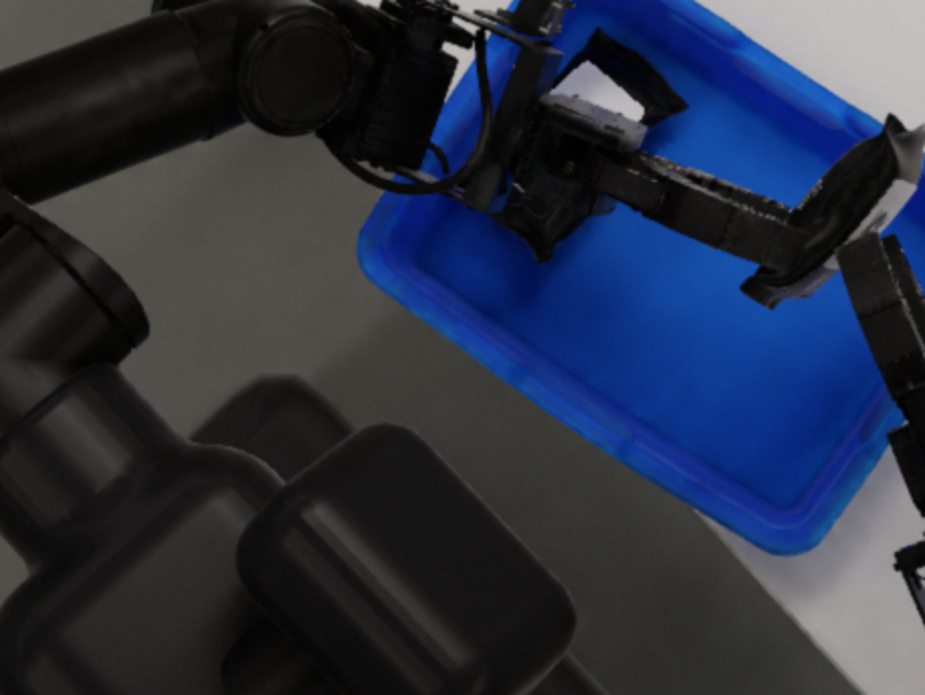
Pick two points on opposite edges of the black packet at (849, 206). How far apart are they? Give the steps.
Physical span ≈ 13.6 cm
Edge pixels: (760, 304), (924, 124)
Span in the image = sqrt((924 - 760)^2 + (304 - 124)^2) = 244 px
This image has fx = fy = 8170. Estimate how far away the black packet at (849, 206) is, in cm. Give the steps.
Distance = focal length * physical span / span in the image = 8170 * 13.6 / 244 = 455.4 cm
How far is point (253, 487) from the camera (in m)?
4.027
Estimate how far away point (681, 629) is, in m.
5.498
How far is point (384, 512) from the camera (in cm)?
393.1
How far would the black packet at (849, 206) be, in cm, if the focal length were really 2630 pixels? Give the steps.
Distance = focal length * physical span / span in the image = 2630 * 13.6 / 244 = 146.6 cm
